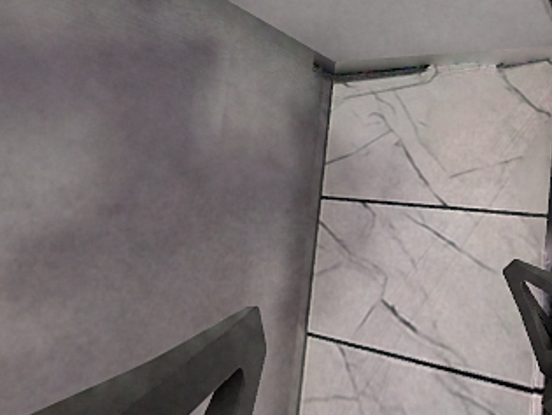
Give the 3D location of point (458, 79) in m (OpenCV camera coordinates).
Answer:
(0.499, -0.347, 1.233)

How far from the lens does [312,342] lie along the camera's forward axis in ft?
4.93

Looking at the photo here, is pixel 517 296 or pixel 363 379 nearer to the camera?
pixel 517 296

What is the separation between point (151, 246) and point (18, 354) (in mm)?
281

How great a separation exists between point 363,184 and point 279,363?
561 millimetres

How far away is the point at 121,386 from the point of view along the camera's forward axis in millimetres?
83

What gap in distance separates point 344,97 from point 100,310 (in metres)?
0.88

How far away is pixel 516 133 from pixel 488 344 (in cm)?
53.5

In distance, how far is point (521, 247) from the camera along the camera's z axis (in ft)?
3.60

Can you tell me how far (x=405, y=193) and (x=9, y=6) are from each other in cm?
93.2

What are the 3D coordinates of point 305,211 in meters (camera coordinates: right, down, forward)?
(0.106, 0.010, 1.462)

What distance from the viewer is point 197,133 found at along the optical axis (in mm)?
1149

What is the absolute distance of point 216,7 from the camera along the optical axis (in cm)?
115.5

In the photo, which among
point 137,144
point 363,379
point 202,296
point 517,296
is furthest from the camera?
point 363,379

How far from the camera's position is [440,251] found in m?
1.24

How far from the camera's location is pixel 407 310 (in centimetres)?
129.8

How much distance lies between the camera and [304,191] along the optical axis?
144.8 centimetres

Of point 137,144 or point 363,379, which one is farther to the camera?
point 363,379

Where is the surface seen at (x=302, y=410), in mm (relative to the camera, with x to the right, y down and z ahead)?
(100, 612, 1514)

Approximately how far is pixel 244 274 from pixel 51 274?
0.46 meters

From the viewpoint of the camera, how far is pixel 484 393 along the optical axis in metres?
1.14

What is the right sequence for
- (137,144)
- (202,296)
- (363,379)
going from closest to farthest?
(137,144), (202,296), (363,379)
